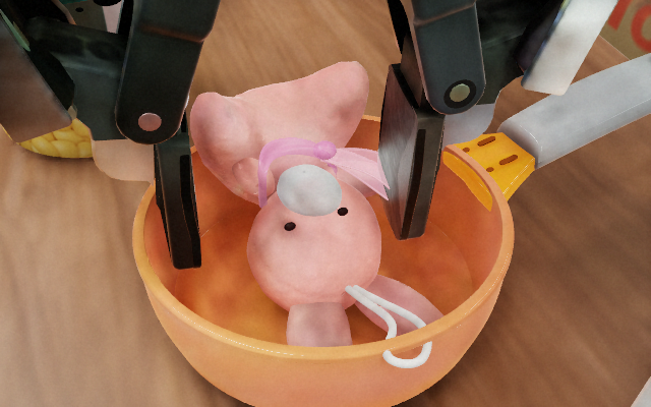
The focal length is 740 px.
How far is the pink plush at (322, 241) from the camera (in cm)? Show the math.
Real size ≈ 6.5 cm
Edges: (272, 84), (349, 326)
Apparent size = √((349 − 272)² + (326 − 84)²) = 254 px
Distance = focal length × real size / apparent size = 740 × 6.5 / 254 = 18.9 cm
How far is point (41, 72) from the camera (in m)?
0.124
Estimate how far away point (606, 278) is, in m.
0.203
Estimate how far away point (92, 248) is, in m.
0.208
